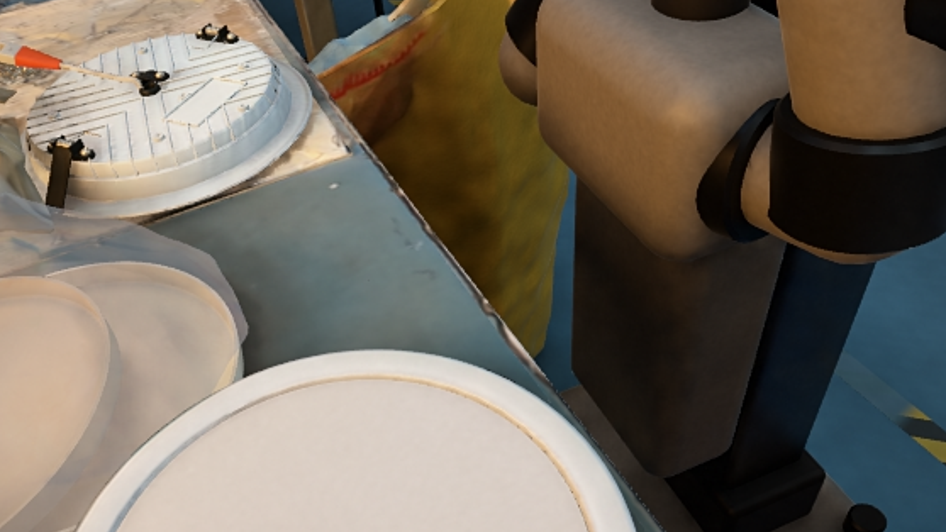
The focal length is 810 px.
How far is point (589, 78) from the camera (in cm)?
51.7
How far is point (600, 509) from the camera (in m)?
0.242
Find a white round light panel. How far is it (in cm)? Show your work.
Location: (187, 109)
Opposite edges: (24, 132), (311, 109)
Span in the image = √((311 − 24)² + (132 − 109)²) = 288 px
Real span ≈ 15.9 cm
Depth = focal length × real span ÷ span in the image = 810 × 15.9 ÷ 288 = 44.7 cm
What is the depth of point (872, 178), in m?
0.392
